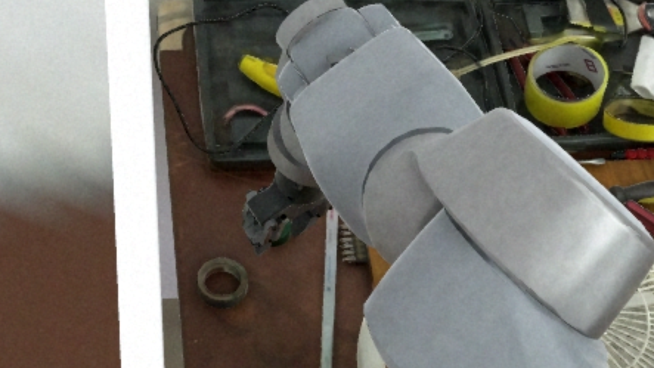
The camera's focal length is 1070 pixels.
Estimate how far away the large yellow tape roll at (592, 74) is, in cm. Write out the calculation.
Physical size ≈ 9.7 cm
Edge pixels: (557, 125), (573, 44)
Apparent size = √((573 - 557)² + (125 - 44)²) = 83 px
Depth = focal length · physical size / apparent size = 1070 · 9.7 / 83 = 125.0 cm
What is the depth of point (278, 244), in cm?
108.9
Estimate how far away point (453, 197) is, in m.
0.430
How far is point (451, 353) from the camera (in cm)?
41.2
